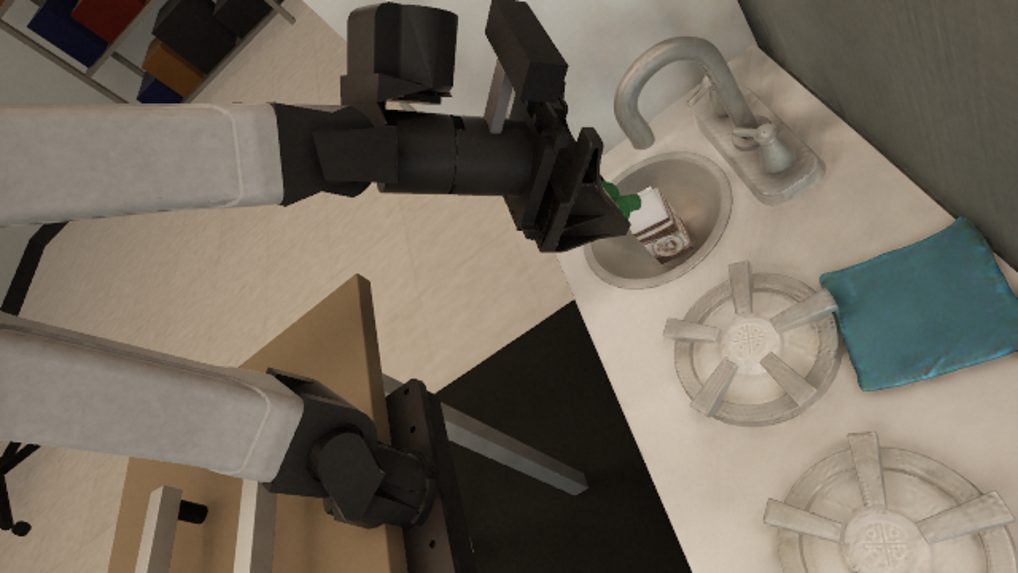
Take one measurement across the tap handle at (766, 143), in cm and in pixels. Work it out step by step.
Real size ≈ 4.9 cm
Edge pixels: (752, 129), (790, 168)
Size in pixels = √((790 - 752)² + (168 - 129)²) = 54 px
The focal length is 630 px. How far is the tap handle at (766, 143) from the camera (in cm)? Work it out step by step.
Distance = focal length · real size / size in pixels = 630 · 4.9 / 54 = 57.2 cm
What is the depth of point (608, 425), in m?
1.113
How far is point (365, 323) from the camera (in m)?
0.605
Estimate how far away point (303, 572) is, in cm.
49.5
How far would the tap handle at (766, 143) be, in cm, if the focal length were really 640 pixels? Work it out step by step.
Distance = focal length · real size / size in pixels = 640 · 4.9 / 54 = 58.1 cm
